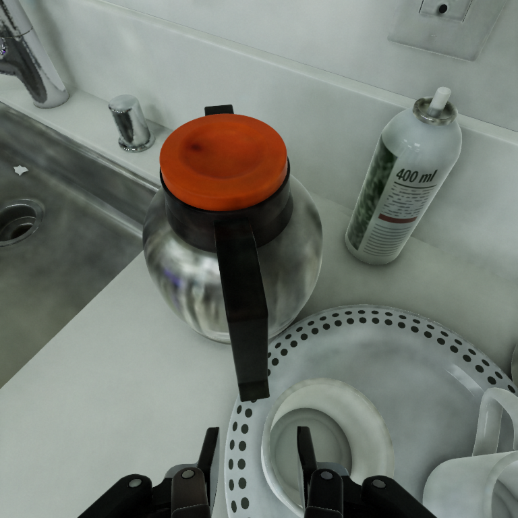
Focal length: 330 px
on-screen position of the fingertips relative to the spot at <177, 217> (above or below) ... below
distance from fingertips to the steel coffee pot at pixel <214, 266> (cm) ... 12
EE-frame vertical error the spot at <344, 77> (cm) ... up: 28
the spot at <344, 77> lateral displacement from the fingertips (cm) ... right: 9
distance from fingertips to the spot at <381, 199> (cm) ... 24
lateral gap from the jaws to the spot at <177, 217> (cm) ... left: 6
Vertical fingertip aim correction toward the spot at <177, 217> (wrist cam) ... up
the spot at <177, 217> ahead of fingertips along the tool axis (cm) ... 6
